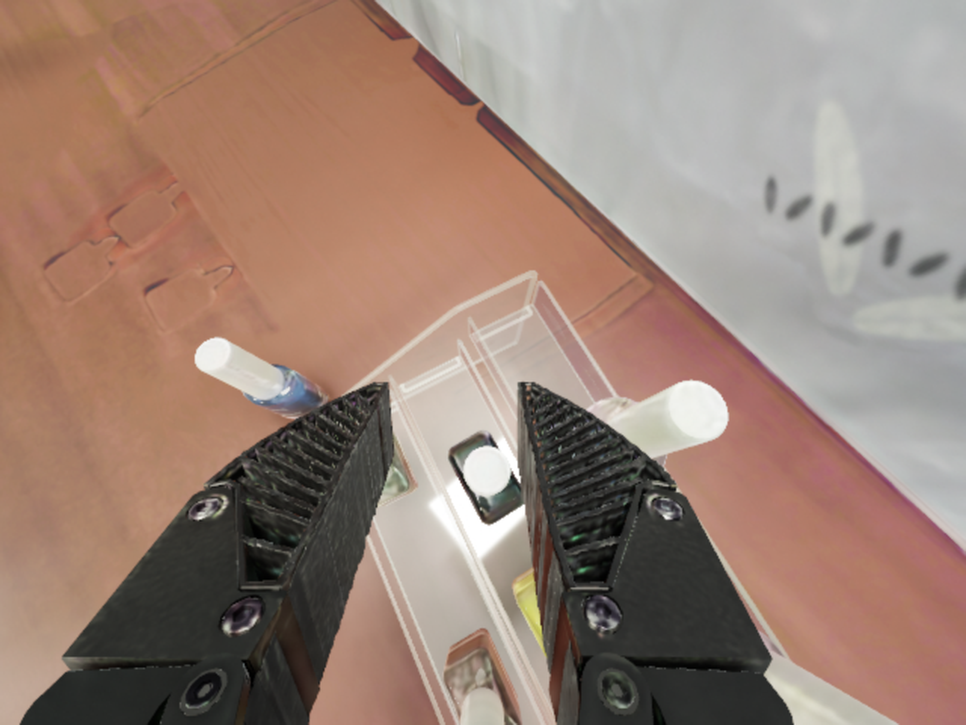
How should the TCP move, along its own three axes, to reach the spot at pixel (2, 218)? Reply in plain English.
It's 33.7cm to the left, 3.4cm up and 20.3cm forward.

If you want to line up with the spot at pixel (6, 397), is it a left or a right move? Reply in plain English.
Left, as far as I can tell.

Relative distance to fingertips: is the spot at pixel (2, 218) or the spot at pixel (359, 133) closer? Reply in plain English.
The spot at pixel (359, 133).

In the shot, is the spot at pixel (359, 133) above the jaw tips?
Yes.

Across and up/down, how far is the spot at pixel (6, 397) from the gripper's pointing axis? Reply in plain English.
Aligning the claw with the spot at pixel (6, 397) in the gripper frame takes 28.3cm to the left and 6.0cm down.

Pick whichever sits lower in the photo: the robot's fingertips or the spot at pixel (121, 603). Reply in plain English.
The spot at pixel (121, 603) is lower in the photo.

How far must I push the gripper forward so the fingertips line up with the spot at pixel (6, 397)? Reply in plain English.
Close to 10.9cm.

